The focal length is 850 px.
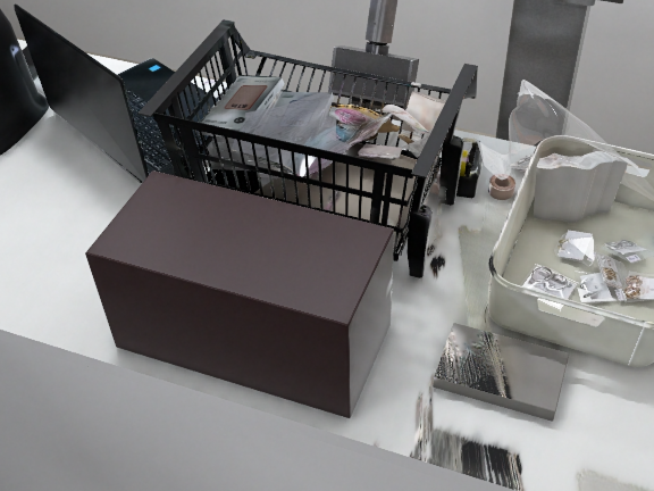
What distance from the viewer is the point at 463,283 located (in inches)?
53.27

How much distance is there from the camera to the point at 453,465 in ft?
3.687

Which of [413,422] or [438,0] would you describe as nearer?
[413,422]

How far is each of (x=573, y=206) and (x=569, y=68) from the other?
0.434 m

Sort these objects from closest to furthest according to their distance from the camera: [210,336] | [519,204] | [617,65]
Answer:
1. [210,336]
2. [519,204]
3. [617,65]

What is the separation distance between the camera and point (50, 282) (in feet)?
4.537

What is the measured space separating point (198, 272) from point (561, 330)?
53.0cm

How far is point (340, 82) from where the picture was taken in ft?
5.107

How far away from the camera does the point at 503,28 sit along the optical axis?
3.110 m

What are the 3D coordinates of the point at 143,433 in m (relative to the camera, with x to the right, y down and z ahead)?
(-0.298, 0.306, 1.391)

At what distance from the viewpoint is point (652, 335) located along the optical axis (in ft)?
3.816

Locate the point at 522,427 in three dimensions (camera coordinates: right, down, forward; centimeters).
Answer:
(26.9, 25.0, 116.1)

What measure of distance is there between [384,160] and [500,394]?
17.33 inches

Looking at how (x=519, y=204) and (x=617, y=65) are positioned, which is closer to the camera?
(x=519, y=204)

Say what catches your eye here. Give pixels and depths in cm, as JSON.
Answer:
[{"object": "black plastic basket", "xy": [176, 84], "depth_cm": 131.9}, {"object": "dark brown box", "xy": [309, 327], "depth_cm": 106.9}, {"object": "plastic bag", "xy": [570, 191], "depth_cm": 139.3}, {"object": "flat grey block", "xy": [530, 367], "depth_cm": 120.3}, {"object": "phone case box", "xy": [250, 91], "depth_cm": 145.2}]

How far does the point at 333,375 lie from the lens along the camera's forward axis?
3.680ft

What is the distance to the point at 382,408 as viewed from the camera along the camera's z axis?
119.1 cm

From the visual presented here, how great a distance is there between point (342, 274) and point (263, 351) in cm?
15.5
